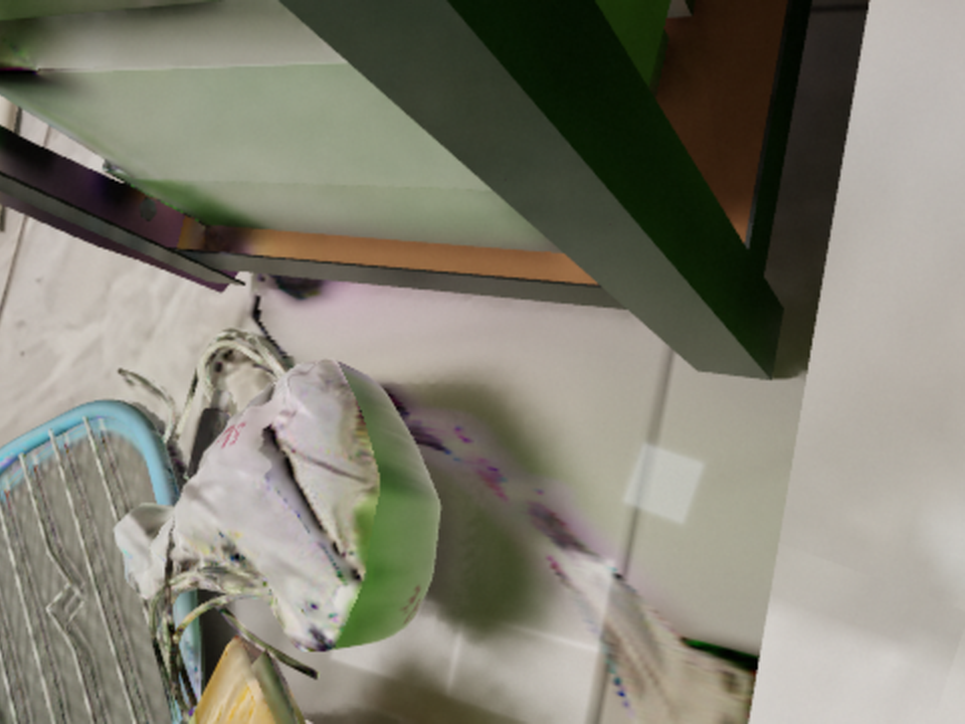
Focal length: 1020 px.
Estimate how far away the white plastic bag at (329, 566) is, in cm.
48.5
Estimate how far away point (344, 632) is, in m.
0.437
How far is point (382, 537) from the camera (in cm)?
45.2
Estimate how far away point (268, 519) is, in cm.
45.8
